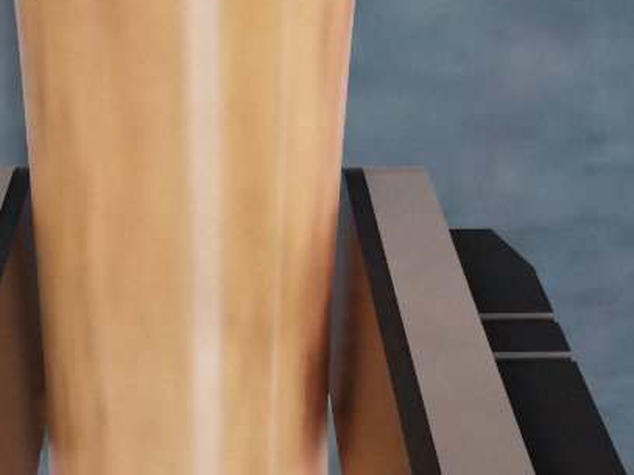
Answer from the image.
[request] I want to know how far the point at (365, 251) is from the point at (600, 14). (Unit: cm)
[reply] I get 8 centimeters.
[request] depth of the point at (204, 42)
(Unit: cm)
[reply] Somewhere near 6 centimeters.
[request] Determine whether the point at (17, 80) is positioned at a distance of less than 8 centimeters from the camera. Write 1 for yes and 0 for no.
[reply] 0
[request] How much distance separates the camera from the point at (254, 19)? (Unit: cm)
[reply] Maybe 6 centimeters.
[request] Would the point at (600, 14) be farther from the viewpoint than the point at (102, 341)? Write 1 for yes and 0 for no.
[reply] 1
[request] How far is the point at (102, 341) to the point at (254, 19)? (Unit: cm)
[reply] That's roughly 3 centimeters.
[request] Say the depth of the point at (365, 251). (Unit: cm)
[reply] It's 8 centimeters away.
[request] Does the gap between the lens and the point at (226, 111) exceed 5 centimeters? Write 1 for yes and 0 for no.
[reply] 1
